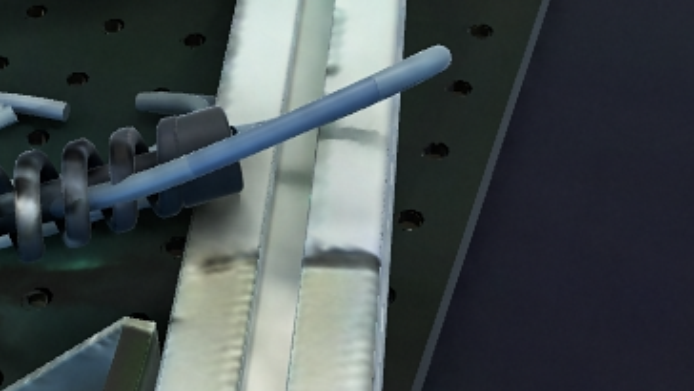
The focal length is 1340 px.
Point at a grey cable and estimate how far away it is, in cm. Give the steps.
Location: (210, 161)
Endpoints: (90, 201), (449, 54)
Size in the image = √((449 - 90)² + (201 - 54)²) = 388 px
Physical size ≈ 7.6 cm
Distance = focal length · physical size / size in the image = 1340 · 7.6 / 388 = 26.2 cm
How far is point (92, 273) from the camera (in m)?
0.32
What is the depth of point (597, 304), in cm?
31.4
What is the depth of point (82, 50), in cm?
38.4
